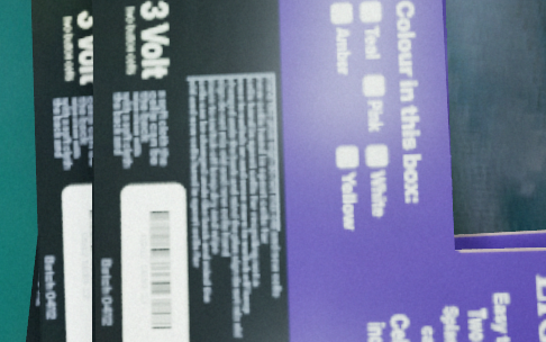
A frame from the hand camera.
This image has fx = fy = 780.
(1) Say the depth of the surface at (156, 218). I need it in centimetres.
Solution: 16.7 cm
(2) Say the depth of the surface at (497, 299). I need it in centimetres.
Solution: 16.1 cm
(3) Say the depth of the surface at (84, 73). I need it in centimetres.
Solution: 17.8 cm
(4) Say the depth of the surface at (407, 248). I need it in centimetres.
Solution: 16.3 cm
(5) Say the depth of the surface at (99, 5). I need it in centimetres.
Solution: 17.1 cm
